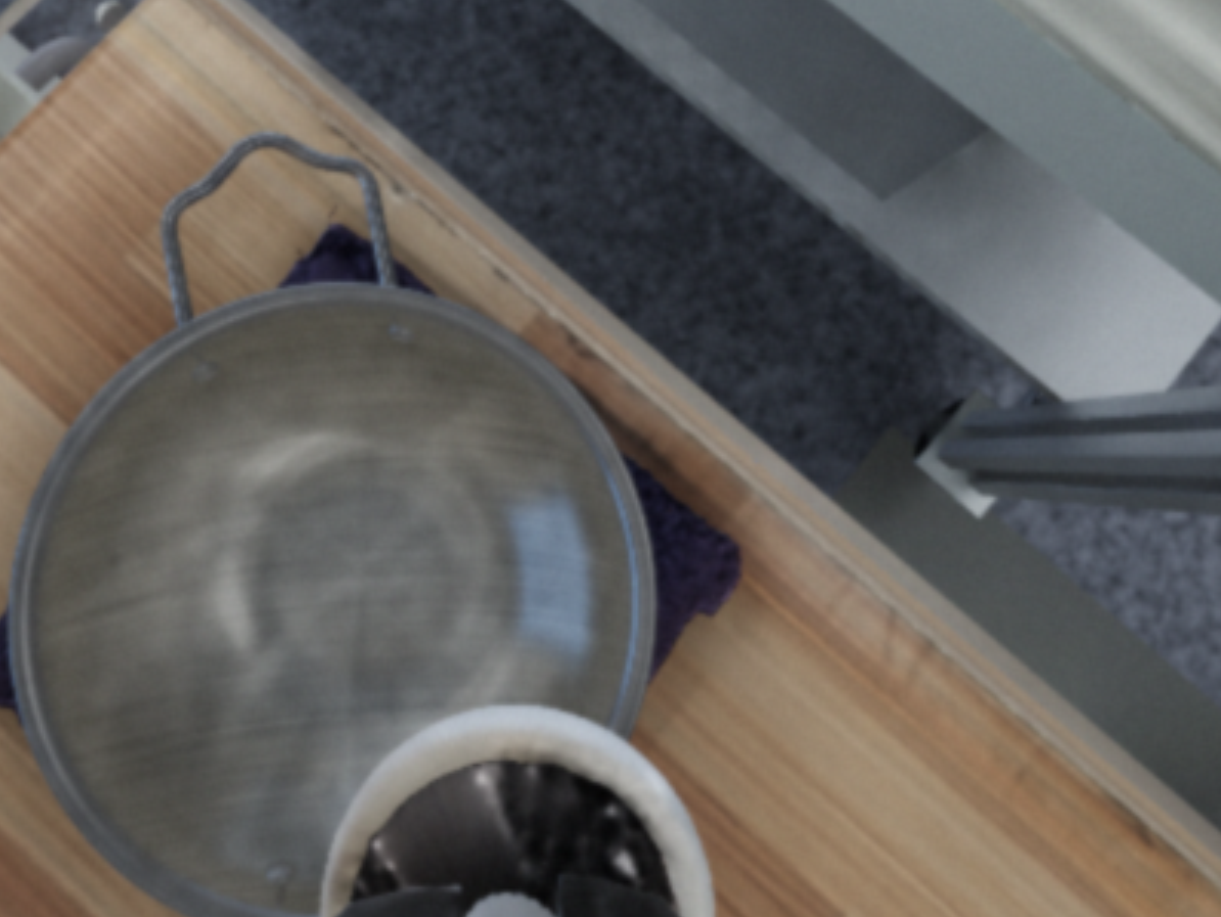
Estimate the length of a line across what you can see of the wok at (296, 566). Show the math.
Actual size ≈ 9.8 cm
Opposite edges: (55, 794), (530, 346)
Size in pixels = √((530 − 55)² + (794 − 346)²) = 653 px
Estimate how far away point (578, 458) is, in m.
0.166
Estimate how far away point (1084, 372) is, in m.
0.544
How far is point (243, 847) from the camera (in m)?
0.159
